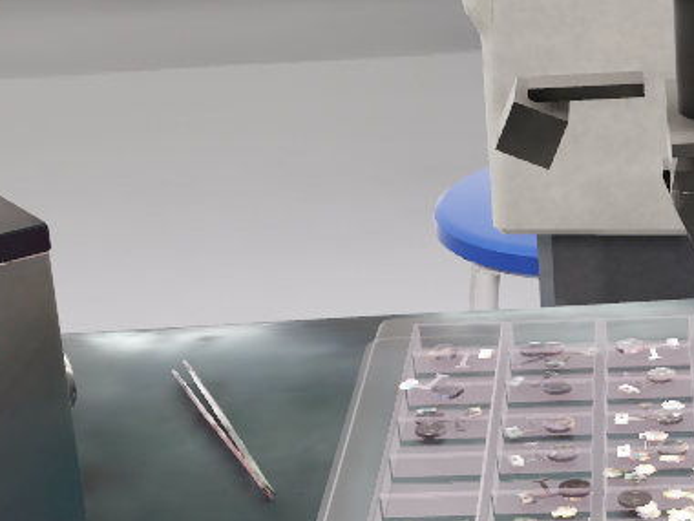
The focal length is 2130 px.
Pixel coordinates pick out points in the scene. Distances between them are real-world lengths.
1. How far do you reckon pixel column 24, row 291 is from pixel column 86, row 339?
approx 8.8 in
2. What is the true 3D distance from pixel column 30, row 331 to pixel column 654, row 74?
18.1 in
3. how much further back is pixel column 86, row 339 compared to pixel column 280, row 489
I'd say 6.6 in.
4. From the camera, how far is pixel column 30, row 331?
Depth: 30.8 in.
